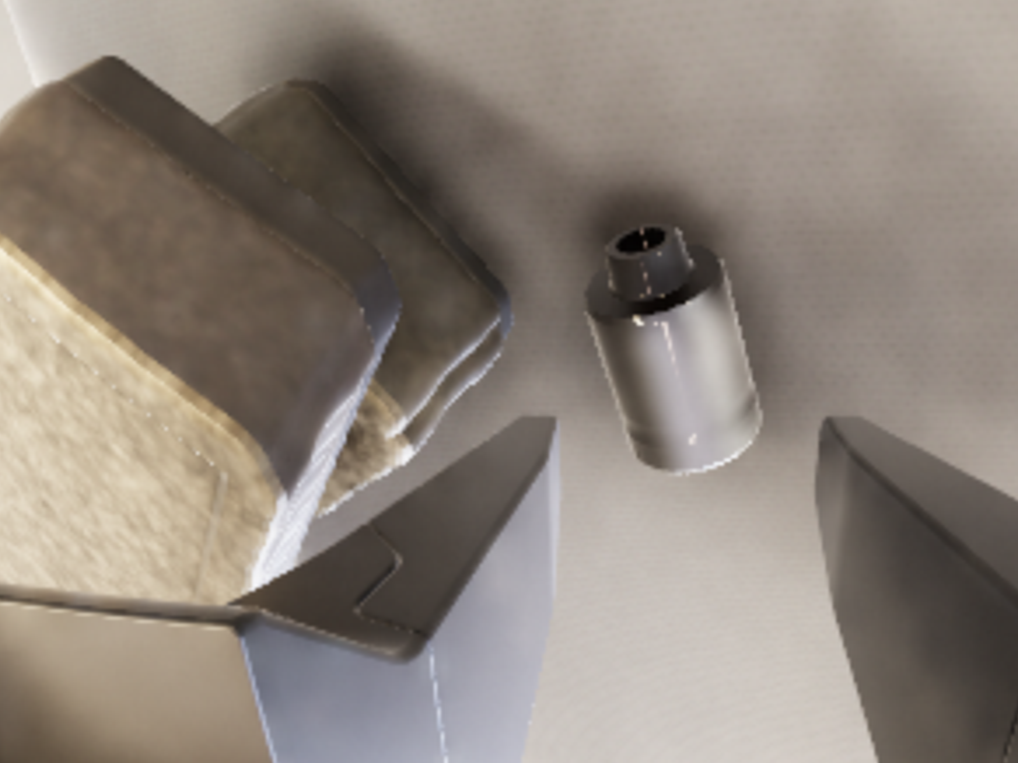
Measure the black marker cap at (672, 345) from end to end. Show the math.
Physical size ≈ 3.2 cm
Endpoints: (635, 227), (712, 468)
Size in pixels = √((712 - 635)² + (468 - 227)²) = 253 px
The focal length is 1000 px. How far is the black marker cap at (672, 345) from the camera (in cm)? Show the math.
Depth = focal length · physical size / size in pixels = 1000 · 3.2 / 253 = 12.6 cm
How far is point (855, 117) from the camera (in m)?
0.11
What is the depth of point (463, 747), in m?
0.07
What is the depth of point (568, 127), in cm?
12.4
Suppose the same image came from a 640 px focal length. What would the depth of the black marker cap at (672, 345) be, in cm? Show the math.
Depth = focal length · physical size / size in pixels = 640 · 3.2 / 253 = 8.1 cm
